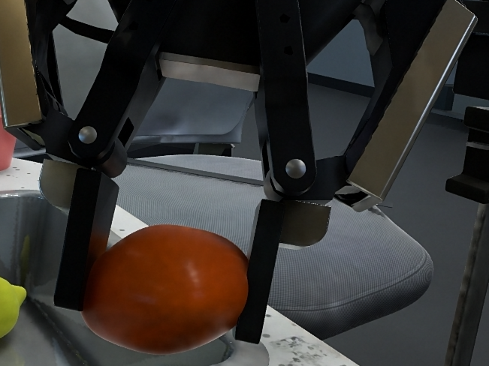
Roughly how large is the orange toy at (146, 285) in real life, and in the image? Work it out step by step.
Real size ≈ 4.0 cm
Edges: (89, 273), (244, 306)
Apparent size = √((244 - 89)² + (306 - 273)²) = 158 px
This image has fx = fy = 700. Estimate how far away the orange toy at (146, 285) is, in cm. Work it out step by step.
Distance = focal length × real size / apparent size = 700 × 4.0 / 158 = 17.7 cm
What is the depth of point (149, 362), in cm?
32.4
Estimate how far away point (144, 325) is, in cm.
16.3
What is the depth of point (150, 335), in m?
0.165
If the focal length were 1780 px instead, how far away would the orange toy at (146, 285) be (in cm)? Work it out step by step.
Distance = focal length × real size / apparent size = 1780 × 4.0 / 158 = 45.1 cm
